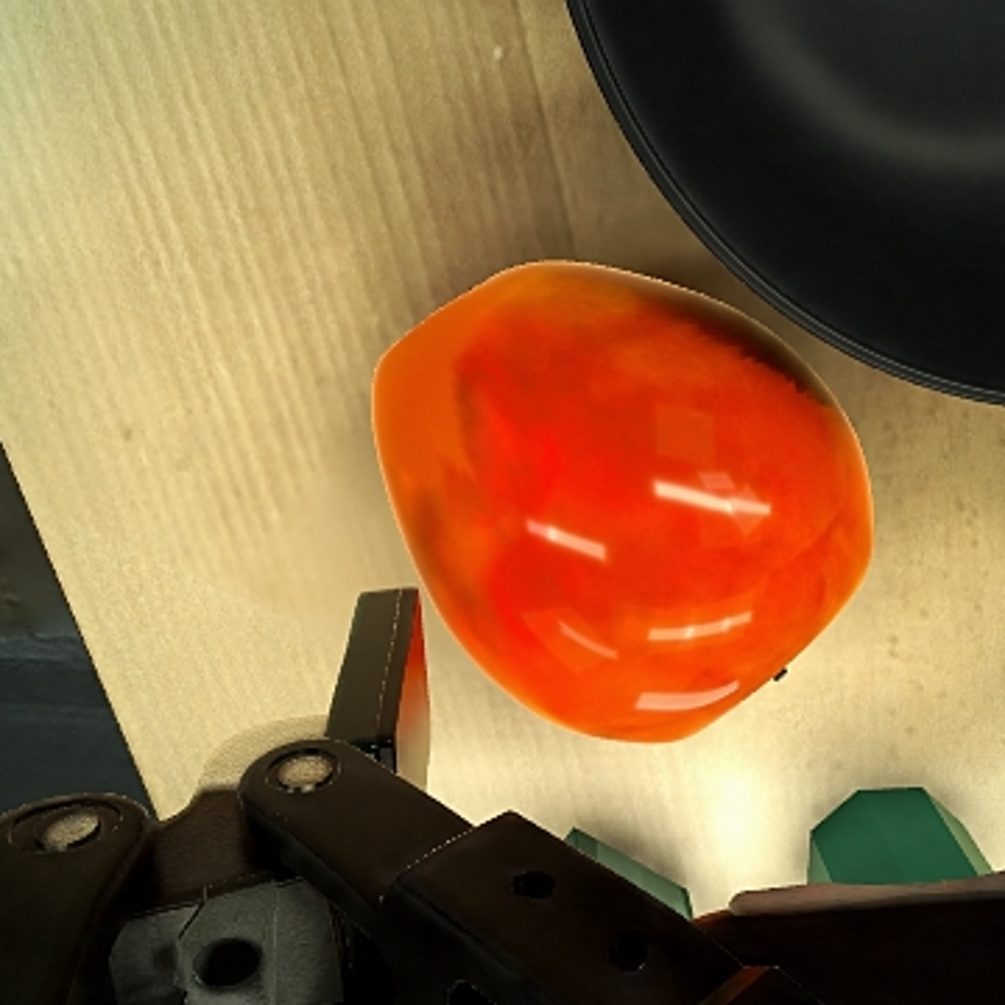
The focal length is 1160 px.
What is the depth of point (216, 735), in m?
0.26
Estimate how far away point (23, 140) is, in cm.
21.9
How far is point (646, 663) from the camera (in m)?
0.18
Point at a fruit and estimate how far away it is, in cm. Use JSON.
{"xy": [629, 420], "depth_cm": 17.4}
